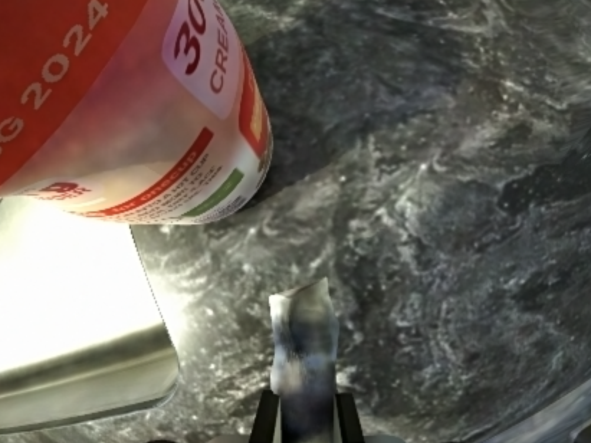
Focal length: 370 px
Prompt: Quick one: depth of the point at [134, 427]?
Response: Around 0.177 m

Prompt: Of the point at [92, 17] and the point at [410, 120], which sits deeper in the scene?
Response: The point at [410, 120]

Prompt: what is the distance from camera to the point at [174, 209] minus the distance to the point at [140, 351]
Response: Around -0.209 m

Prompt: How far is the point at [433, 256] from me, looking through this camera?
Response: Around 0.173 m

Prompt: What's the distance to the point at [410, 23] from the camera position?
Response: Around 0.176 m

